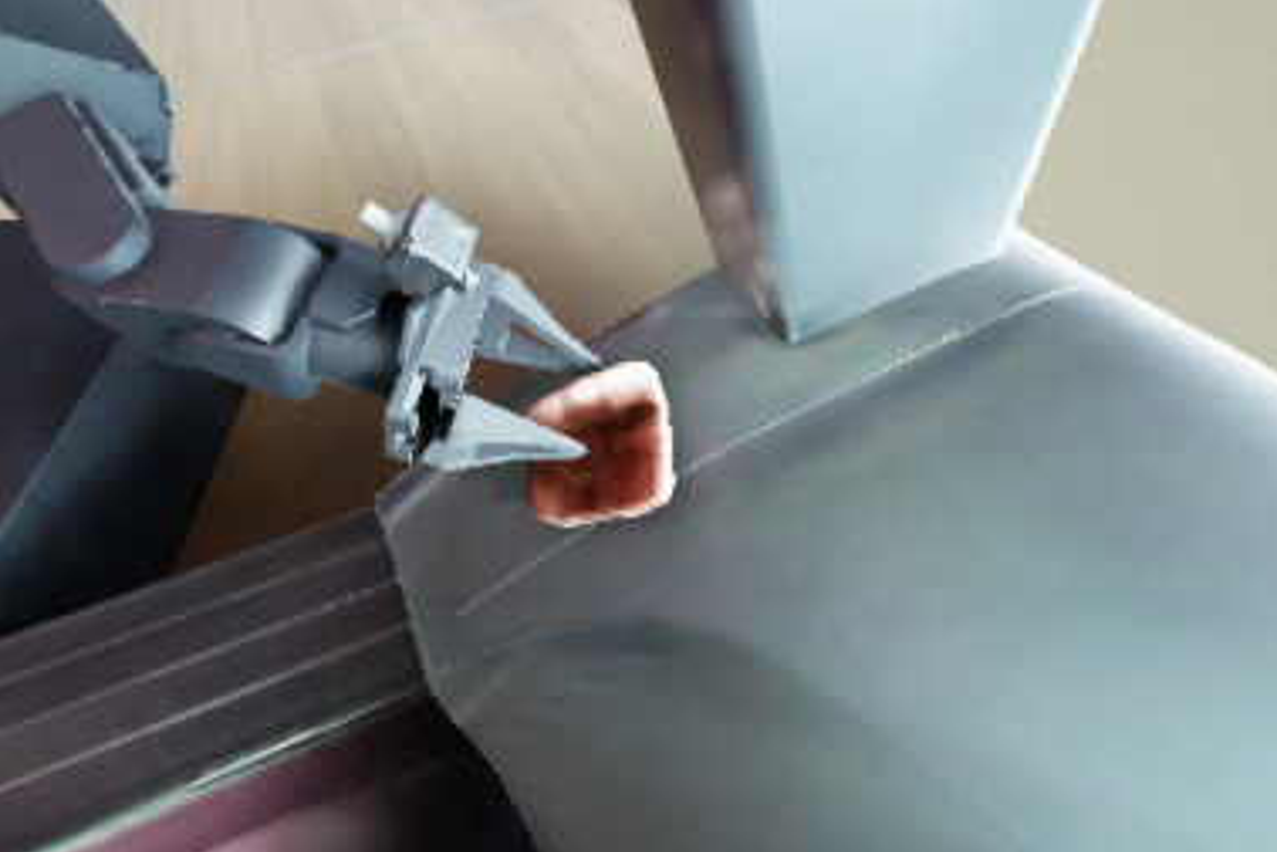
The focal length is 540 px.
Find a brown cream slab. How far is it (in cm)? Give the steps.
Pixel: (616, 397)
Opposite edges: (599, 371), (599, 519)
Span in the image = 519 − 371 = 148 px
Real span ≈ 8.5 cm
Depth = focal length × real span ÷ span in the image = 540 × 8.5 ÷ 148 = 31.0 cm
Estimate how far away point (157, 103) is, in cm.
33.0
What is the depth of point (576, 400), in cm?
32.0
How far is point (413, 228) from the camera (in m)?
0.192
